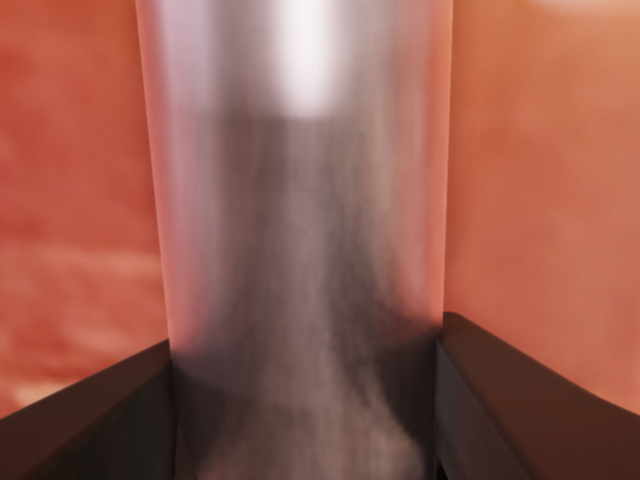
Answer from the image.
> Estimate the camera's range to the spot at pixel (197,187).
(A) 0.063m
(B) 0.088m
A
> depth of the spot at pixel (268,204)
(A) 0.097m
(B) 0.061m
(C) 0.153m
B
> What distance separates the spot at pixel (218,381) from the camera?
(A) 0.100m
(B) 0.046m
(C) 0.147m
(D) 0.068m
D
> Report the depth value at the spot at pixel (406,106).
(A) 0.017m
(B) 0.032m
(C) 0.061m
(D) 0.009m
C
